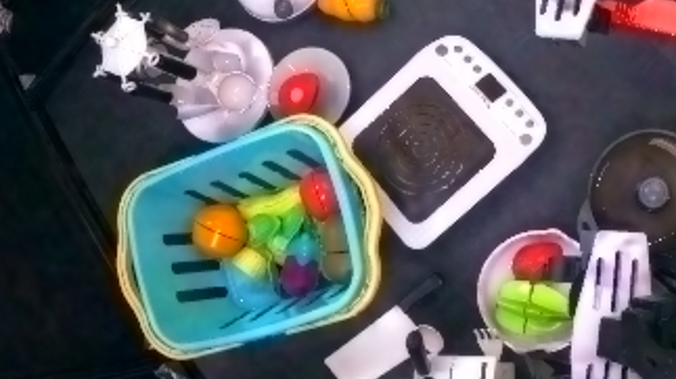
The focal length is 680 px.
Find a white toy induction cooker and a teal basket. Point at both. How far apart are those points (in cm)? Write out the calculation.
White toy induction cooker: pixel (427, 179), depth: about 66.3 cm
Teal basket: pixel (162, 197), depth: about 68.1 cm
Gap across the image: about 27.5 cm
Depth gap = 68.1 - 66.3 = 1.8 cm
Total distance = sqrt(gap across the image^2 + depth gap^2) = sqrt(27.5^2 + 1.8^2) = 27.6 cm
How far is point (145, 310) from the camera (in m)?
0.637
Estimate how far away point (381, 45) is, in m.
0.741
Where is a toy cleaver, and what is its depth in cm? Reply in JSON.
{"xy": [381, 344], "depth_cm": 67.8}
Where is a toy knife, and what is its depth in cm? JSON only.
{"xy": [670, 21], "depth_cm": 64.3}
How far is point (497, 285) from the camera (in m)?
0.652
